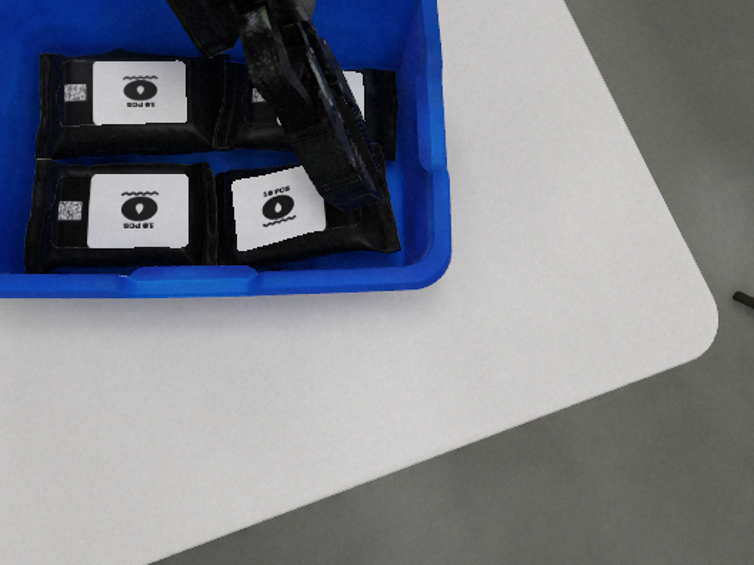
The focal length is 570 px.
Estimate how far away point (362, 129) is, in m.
0.356
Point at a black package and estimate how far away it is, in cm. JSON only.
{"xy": [180, 233], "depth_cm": 39.4}
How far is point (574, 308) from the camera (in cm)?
43.1
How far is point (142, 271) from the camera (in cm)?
35.1
